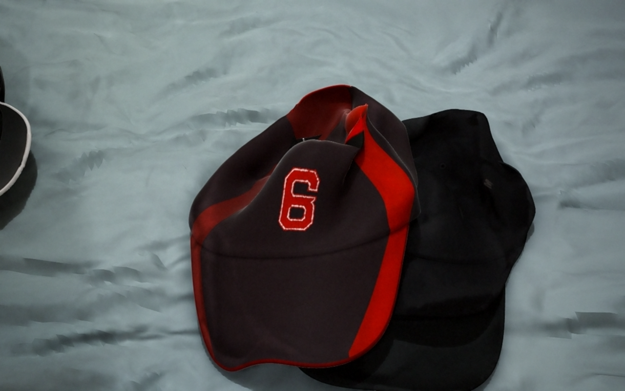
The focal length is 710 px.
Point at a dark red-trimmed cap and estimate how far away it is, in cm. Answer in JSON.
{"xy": [294, 274], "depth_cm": 53.2}
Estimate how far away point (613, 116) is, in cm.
77.2
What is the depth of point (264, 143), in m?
0.668
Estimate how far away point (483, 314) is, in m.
0.568
